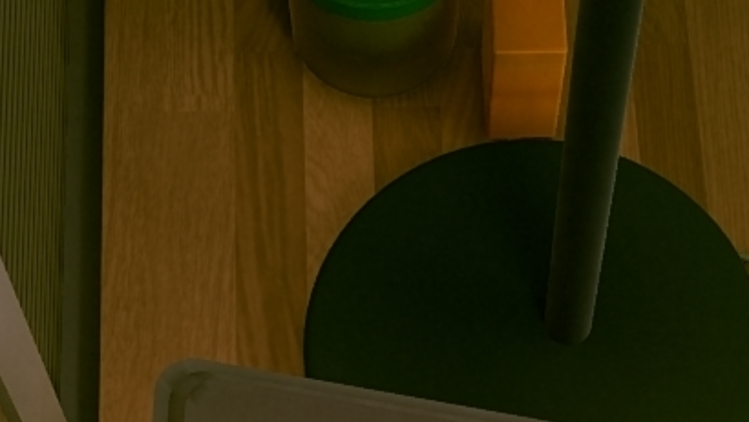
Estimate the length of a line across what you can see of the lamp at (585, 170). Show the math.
Physical size ≈ 3.1 cm
Opposite edges: (560, 167), (615, 174)
Size in the image = √((615 - 560)² + (174 - 167)²) = 55 px
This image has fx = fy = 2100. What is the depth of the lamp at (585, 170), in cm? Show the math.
Depth = focal length · physical size / size in the image = 2100 · 3.1 / 55 = 118.4 cm
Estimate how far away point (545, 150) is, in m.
1.476
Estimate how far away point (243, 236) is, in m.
1.468
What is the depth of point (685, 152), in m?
1.506
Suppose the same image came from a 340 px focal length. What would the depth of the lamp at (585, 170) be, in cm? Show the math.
Depth = focal length · physical size / size in the image = 340 · 3.1 / 55 = 19.2 cm
